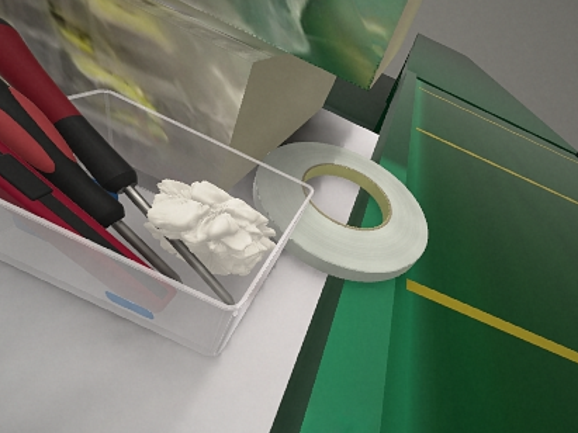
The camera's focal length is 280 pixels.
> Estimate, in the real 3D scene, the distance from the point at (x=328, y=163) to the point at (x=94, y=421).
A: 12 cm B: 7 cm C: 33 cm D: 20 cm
D
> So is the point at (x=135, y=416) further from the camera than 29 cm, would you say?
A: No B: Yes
A
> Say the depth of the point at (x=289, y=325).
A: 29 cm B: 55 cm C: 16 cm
C
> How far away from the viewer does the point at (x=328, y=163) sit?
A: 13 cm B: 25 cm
B
